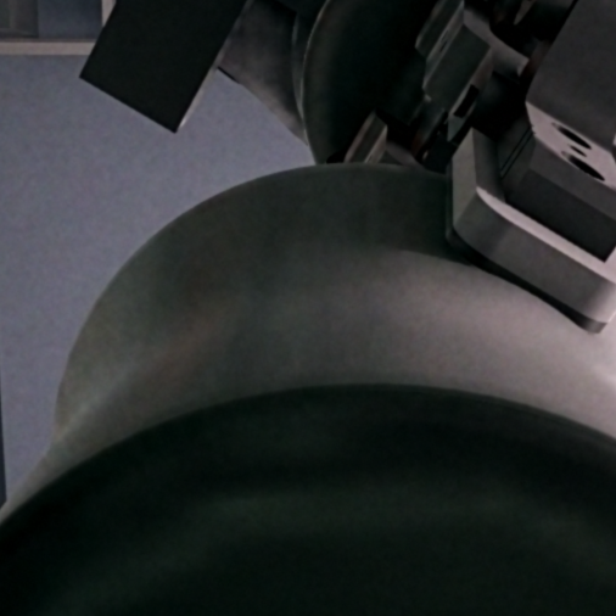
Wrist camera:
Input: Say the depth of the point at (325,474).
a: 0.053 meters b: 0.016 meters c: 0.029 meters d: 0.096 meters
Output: d
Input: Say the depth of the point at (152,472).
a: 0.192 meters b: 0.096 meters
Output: b
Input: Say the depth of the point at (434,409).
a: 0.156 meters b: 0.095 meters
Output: b
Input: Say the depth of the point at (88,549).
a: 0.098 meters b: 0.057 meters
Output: a
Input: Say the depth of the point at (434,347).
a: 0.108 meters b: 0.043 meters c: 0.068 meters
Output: a
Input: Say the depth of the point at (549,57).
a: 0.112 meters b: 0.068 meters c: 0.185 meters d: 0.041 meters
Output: c
